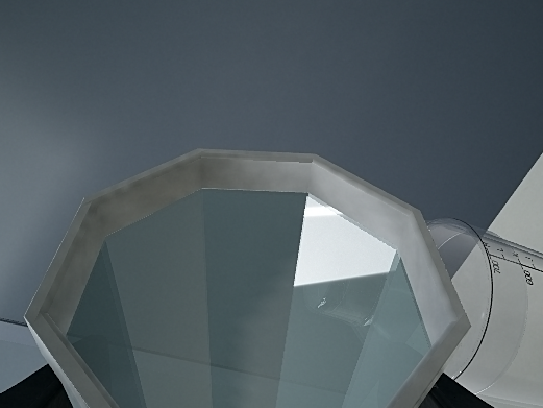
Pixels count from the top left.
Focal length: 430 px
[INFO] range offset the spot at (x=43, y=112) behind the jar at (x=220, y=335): 61 cm
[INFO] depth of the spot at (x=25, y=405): 9 cm
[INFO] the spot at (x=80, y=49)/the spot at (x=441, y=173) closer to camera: the spot at (x=80, y=49)
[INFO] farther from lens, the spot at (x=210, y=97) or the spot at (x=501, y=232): the spot at (x=210, y=97)
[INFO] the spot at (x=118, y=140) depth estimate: 81 cm
